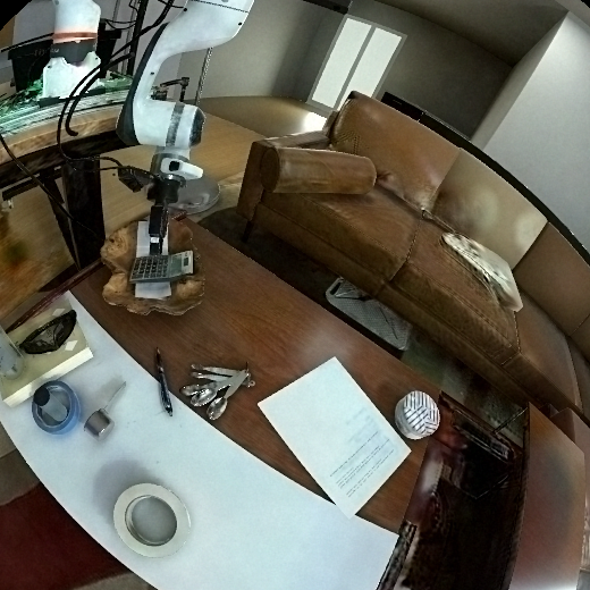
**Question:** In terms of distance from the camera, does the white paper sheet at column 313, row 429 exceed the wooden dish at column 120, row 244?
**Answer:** No.

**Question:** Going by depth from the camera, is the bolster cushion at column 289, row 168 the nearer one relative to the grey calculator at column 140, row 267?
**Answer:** No.

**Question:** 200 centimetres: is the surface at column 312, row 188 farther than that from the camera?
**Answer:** No.

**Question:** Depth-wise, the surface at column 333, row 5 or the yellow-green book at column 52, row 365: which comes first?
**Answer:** The yellow-green book at column 52, row 365.

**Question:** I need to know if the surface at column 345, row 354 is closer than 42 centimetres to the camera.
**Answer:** No.

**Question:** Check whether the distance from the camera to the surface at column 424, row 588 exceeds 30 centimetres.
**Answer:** Yes.

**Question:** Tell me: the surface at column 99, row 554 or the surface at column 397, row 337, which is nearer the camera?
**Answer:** The surface at column 99, row 554.

